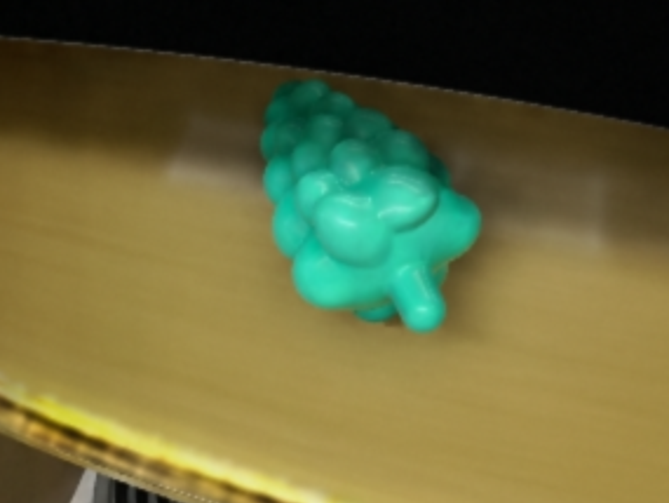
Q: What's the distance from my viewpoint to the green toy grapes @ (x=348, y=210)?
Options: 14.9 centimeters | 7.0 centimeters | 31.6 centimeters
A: 14.9 centimeters
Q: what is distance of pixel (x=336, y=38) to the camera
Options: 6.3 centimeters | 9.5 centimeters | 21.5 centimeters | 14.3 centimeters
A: 21.5 centimeters
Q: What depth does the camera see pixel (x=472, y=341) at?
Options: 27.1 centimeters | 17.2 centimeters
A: 17.2 centimeters
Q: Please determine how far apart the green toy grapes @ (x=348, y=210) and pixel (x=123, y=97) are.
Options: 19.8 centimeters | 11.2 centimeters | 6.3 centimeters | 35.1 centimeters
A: 11.2 centimeters
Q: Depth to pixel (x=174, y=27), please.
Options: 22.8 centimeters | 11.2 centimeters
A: 22.8 centimeters
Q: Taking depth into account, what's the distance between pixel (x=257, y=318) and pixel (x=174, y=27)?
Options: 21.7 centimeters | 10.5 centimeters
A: 10.5 centimeters
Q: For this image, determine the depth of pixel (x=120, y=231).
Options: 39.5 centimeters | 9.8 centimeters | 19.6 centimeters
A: 19.6 centimeters
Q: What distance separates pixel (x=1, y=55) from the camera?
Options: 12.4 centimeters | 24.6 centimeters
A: 24.6 centimeters
